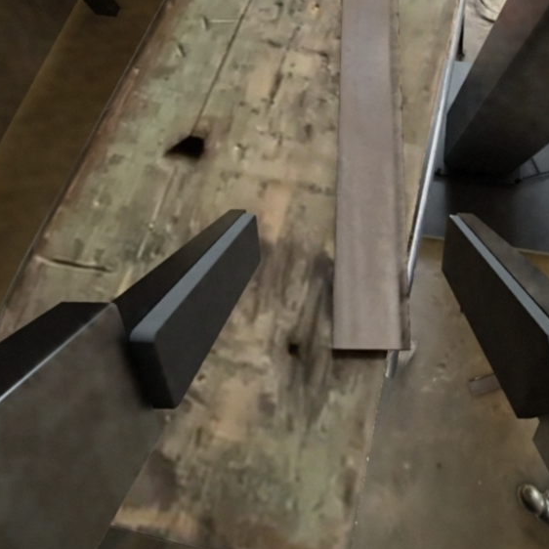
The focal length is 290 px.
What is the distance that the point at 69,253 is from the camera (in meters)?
0.154

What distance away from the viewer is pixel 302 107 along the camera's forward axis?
13.1 cm

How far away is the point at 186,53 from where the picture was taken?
149 mm

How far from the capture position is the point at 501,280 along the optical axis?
0.040 metres

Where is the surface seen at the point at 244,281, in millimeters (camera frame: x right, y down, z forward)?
(-5, 0, 74)

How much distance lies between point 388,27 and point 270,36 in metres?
0.063

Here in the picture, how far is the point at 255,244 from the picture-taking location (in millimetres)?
79

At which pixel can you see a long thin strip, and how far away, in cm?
[363,19], 12.1 cm

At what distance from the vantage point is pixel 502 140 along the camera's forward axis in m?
0.399

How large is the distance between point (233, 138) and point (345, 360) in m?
0.112

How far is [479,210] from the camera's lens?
1.754ft

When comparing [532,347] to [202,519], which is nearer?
[532,347]

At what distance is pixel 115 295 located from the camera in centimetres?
14.7

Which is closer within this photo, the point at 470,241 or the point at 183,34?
the point at 470,241

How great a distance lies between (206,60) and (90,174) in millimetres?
79

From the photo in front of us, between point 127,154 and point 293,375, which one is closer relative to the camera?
point 293,375

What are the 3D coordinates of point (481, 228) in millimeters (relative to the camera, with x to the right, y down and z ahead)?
(48, -11, 56)

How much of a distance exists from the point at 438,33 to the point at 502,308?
0.159 m
